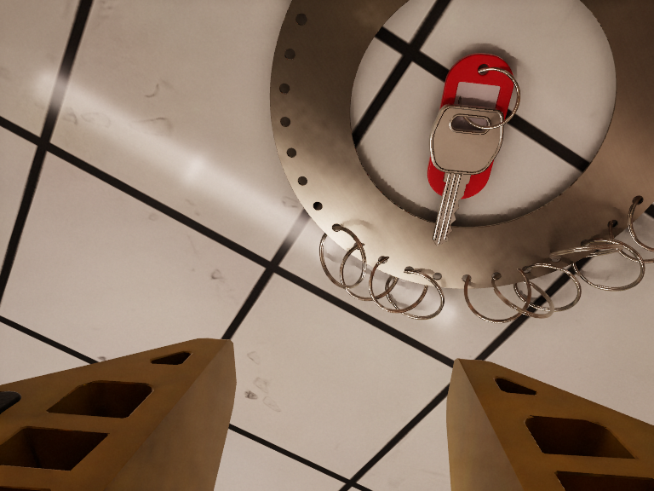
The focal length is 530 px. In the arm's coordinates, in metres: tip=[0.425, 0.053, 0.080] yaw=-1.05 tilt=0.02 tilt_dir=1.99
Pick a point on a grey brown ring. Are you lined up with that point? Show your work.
Grey brown ring: pixel (343, 24)
Going straight down, the gripper lands at: (365, 152)
Gap right in the picture ≈ -0.009 m
Gap up in the picture ≈ 0.044 m
Picture right, in the arm's axes = (cos(yaw), sin(yaw)) = (cos(-1.05), sin(-1.05)) = (0.498, -0.867)
Picture up, in the arm's axes = (-sin(yaw), cos(yaw)) = (0.867, 0.498)
Move = gap right · picture right + gap up · picture up = -0.009 · (0.498, -0.867) + 0.044 · (0.867, 0.498) = (0.034, 0.030) m
New position = tip + move = (0.425, 0.053) + (0.034, 0.030) = (0.459, 0.083) m
Length of the move = √(0.034² + 0.030²) = 0.045 m
Lined up (within 0.02 m)? 0.045 ≥ 0.02, so no
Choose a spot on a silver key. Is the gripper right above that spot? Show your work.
Silver key: pixel (467, 117)
Going straight down, the gripper lands at: (365, 152)
Gap right in the picture ≈ 0.033 m
Gap up in the picture ≈ 0.018 m
Picture right, in the arm's axes = (cos(yaw), sin(yaw)) = (cos(-1.05), sin(-1.05)) = (0.498, -0.867)
Picture up, in the arm's axes = (-sin(yaw), cos(yaw)) = (0.867, 0.498)
Move = gap right · picture right + gap up · picture up = 0.033 · (0.498, -0.867) + 0.018 · (0.867, 0.498) = (0.032, -0.020) m
New position = tip + move = (0.425, 0.053) + (0.032, -0.020) = (0.457, 0.033) m
Length of the move = √(0.032² + (-0.020)²) = 0.038 m
Lined up (within 0.02 m)? 0.038 ≥ 0.02, so no
